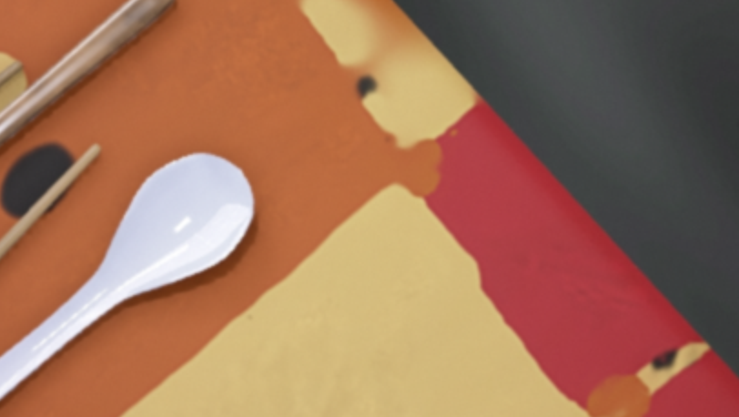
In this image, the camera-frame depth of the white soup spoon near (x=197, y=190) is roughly 105.9cm.
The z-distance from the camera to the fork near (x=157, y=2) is 107.5cm.
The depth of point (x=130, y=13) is 107.3cm.
